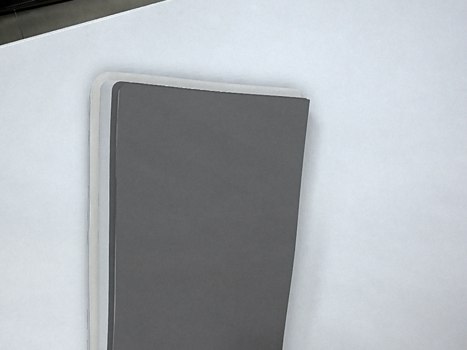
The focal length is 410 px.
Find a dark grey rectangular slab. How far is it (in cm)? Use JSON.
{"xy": [165, 183], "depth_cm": 18.1}
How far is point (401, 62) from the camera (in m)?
0.194
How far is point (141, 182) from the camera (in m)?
0.181
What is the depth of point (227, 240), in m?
0.186
